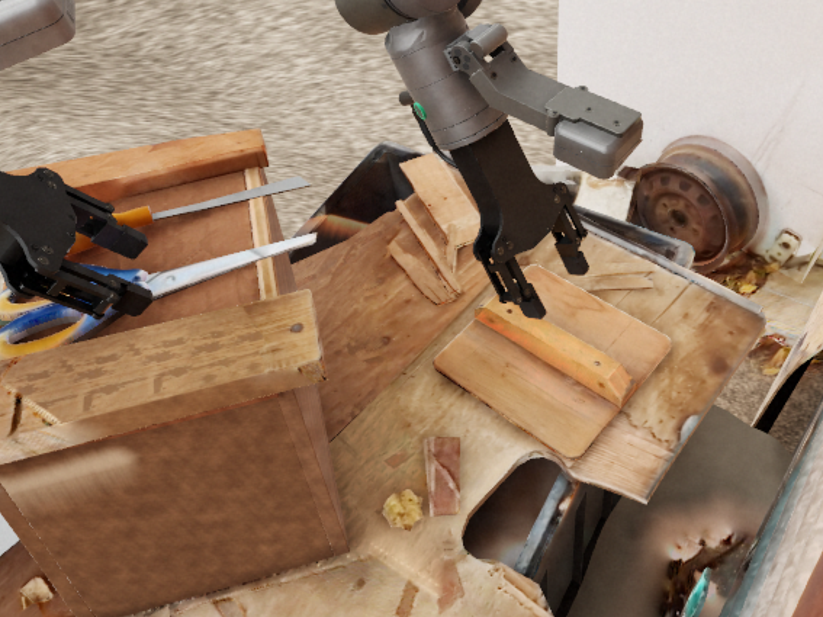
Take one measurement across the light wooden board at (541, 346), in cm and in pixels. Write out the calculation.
Physical size ≈ 14.8 cm
Edge pixels: (479, 303), (625, 404)
Size in pixels = √((625 − 479)² + (404 − 303)²) = 178 px
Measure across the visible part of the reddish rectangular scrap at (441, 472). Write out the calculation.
Physical size ≈ 6.4 cm
Edge pixels: (441, 437), (441, 515)
Size in pixels = 515 − 437 = 78 px
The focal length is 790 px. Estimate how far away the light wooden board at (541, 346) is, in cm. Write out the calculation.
Depth = focal length × physical size / size in pixels = 790 × 14.8 / 178 = 65.7 cm
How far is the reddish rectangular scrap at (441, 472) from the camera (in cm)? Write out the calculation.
Depth = focal length × physical size / size in pixels = 790 × 6.4 / 78 = 64.8 cm
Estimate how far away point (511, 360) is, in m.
0.679
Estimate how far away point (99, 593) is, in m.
0.547
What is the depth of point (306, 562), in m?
0.589
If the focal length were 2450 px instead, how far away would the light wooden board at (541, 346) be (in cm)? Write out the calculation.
Depth = focal length × physical size / size in pixels = 2450 × 14.8 / 178 = 203.7 cm
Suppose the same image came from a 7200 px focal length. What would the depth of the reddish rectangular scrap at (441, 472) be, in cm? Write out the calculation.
Depth = focal length × physical size / size in pixels = 7200 × 6.4 / 78 = 590.8 cm
